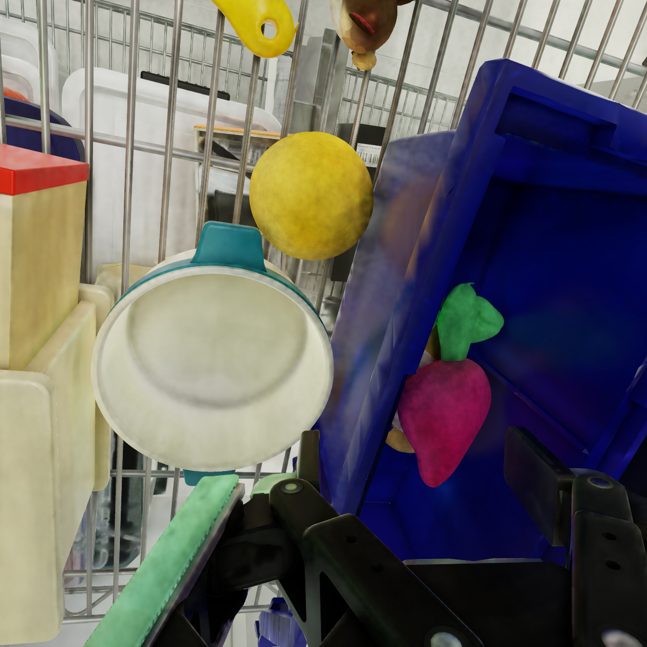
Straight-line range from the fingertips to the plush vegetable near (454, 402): 3.2 inches.
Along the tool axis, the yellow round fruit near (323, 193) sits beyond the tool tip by 2.1 inches.
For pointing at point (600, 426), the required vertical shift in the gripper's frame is down.
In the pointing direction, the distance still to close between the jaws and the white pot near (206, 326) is 4.6 inches.
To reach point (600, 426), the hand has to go right.
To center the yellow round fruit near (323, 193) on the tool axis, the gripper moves 1.3 inches to the left and 3.9 inches up.
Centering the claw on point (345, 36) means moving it 0.9 inches to the left and 6.9 inches up.
